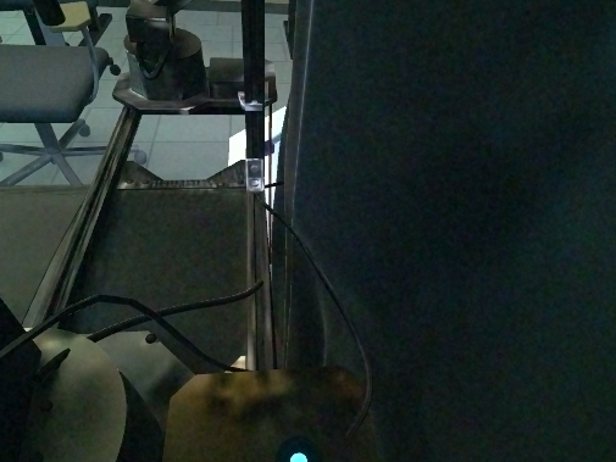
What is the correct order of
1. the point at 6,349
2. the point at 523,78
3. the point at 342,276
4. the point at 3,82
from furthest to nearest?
1. the point at 3,82
2. the point at 342,276
3. the point at 523,78
4. the point at 6,349

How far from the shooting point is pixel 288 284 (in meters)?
0.678

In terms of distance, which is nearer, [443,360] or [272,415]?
[272,415]

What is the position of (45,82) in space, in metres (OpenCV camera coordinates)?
(-0.831, -0.472, 1.295)

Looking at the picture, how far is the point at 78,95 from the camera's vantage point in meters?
1.273

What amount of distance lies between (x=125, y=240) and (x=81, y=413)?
0.800 feet

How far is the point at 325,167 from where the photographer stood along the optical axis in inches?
14.70

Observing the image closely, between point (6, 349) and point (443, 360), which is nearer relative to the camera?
point (6, 349)

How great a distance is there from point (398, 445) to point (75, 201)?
0.405 metres

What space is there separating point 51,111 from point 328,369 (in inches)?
51.36

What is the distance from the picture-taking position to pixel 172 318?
357mm

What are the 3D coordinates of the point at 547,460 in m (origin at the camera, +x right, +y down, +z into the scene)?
(0.103, 0.099, 0.177)

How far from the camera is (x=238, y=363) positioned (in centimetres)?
31.1

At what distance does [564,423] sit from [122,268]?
1.190ft

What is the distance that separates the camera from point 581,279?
0.169 meters

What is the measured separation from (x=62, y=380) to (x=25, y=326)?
6.73 inches

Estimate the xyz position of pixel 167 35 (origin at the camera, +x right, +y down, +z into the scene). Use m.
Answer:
(-0.174, -0.242, 0.506)

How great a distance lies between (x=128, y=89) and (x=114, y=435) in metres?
0.522

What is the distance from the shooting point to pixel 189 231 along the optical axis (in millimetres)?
434

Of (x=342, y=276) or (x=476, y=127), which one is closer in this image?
(x=476, y=127)

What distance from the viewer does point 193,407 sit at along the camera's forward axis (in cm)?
23.4

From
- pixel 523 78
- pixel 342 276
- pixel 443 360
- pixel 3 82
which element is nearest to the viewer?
pixel 523 78

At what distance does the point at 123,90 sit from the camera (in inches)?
22.97
